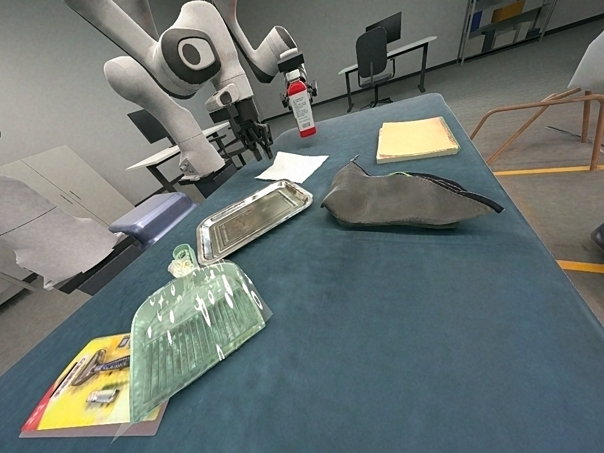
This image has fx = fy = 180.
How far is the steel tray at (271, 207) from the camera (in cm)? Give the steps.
Real size ≈ 26.0 cm
Edge pixels: (197, 248), (300, 186)
Size in the image = √((300 − 197)² + (248 − 186)²) = 120 px
Distance = focal length × real size ÷ size in the image = 180 × 26.0 ÷ 120 = 39.0 cm
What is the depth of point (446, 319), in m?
0.171
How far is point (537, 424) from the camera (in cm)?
11.7
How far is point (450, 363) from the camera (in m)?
0.149
